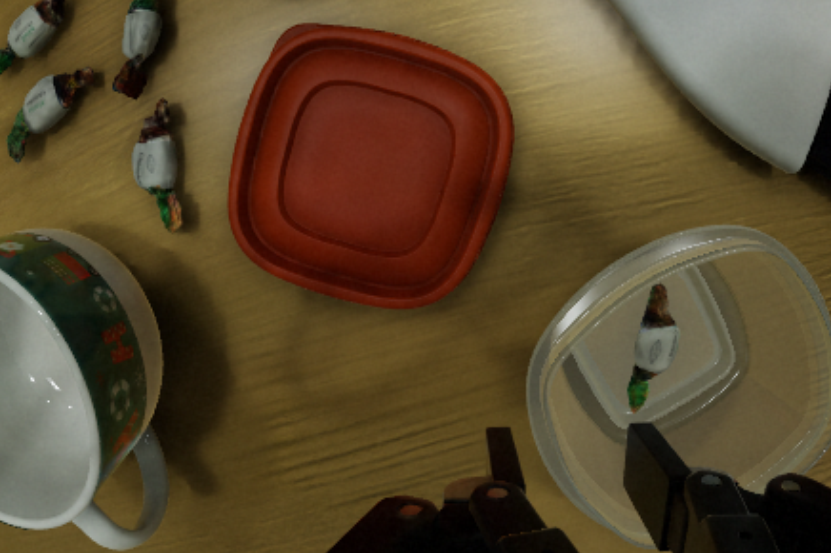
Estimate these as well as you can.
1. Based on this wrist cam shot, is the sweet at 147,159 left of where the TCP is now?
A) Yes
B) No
A)
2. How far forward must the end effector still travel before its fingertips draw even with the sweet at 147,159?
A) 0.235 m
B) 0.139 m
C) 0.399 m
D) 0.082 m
D)
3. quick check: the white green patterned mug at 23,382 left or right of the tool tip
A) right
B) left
B)
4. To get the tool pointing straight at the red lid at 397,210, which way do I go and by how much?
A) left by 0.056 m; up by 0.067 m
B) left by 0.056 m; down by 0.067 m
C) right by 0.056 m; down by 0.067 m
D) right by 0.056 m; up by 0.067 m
A)
